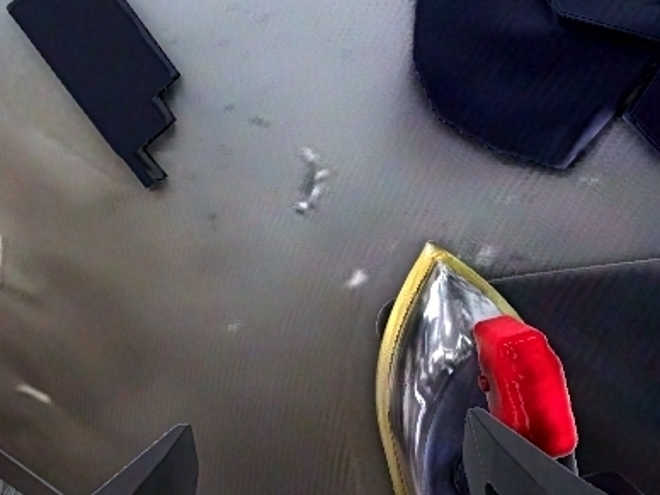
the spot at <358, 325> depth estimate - 33.1 cm
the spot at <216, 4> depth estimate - 31.0 cm
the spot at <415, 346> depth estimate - 29.5 cm
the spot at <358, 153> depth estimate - 32.1 cm
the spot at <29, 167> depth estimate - 31.5 cm
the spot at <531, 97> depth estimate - 31.4 cm
